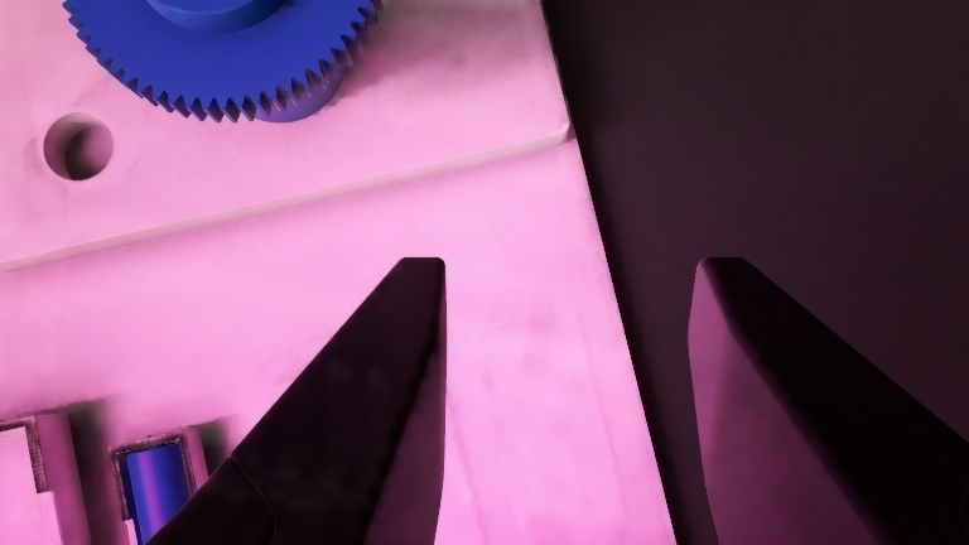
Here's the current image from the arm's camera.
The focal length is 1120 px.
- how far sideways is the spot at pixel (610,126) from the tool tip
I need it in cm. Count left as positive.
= -2.5
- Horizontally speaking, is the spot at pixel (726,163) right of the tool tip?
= Yes.
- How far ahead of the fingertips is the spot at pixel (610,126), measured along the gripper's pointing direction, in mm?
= 178
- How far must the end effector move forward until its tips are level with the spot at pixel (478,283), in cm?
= 14.5
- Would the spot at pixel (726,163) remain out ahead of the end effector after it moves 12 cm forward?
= Yes.
